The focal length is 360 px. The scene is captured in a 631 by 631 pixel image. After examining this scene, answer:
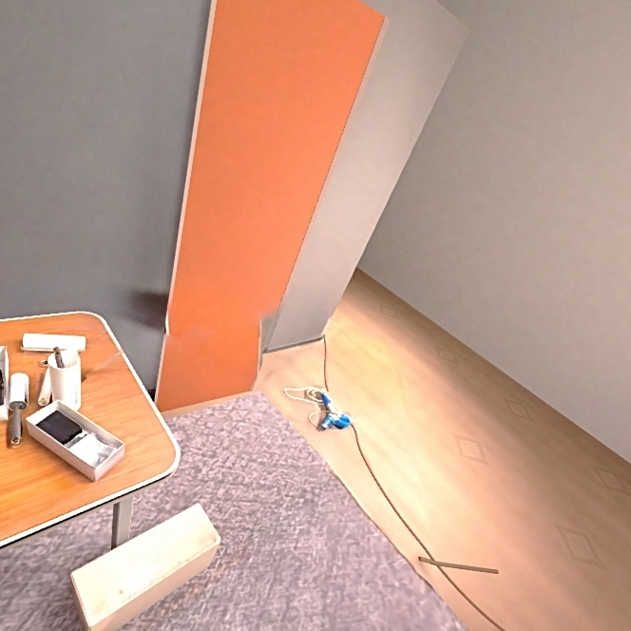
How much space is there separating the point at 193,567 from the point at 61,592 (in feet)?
1.478

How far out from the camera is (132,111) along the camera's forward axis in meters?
1.112

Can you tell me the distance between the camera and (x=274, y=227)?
1.582m

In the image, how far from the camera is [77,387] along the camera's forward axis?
0.840 meters

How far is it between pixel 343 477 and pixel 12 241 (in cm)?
181.2

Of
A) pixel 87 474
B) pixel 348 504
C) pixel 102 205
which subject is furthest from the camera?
pixel 348 504

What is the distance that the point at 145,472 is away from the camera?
0.814 meters

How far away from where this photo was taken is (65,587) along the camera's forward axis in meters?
1.031

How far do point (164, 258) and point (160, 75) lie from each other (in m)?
0.614

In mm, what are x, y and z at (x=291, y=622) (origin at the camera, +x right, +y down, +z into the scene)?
(-102, 1183, 1238)

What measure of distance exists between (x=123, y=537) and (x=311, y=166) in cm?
154.1

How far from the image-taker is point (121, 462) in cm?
81.0

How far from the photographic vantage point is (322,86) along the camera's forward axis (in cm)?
136.8

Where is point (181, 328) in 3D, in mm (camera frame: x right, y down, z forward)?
(-626, 72, 1569)

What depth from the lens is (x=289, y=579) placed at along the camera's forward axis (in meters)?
1.366

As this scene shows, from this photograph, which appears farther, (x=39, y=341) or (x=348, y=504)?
(x=348, y=504)

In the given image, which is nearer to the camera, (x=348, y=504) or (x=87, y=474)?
(x=87, y=474)

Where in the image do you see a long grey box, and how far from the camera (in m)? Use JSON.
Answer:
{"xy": [101, 434], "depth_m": 0.817}
